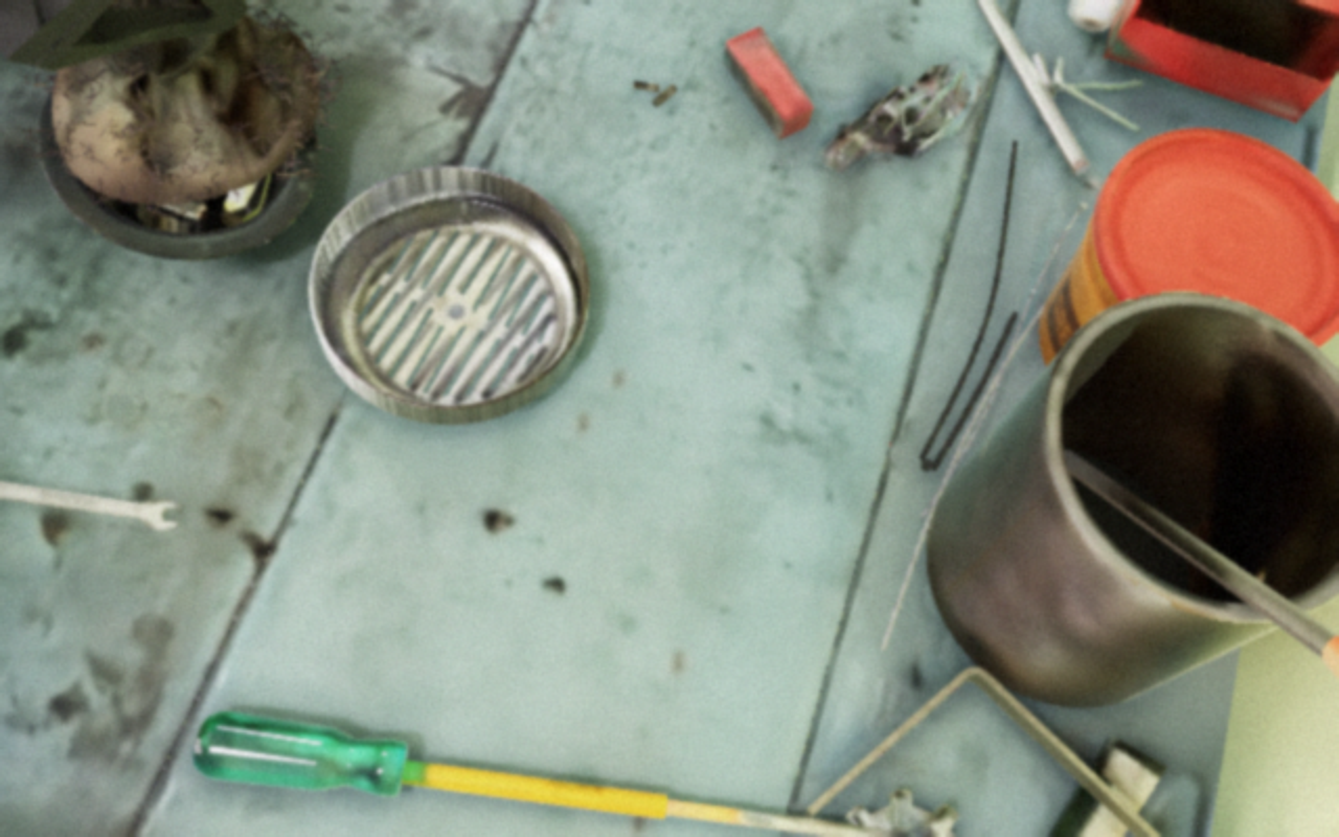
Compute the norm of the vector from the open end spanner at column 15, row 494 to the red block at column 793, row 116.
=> around 0.374 m
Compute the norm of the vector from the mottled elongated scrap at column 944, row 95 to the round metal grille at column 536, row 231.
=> around 0.204 m
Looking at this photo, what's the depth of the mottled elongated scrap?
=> around 0.625 m
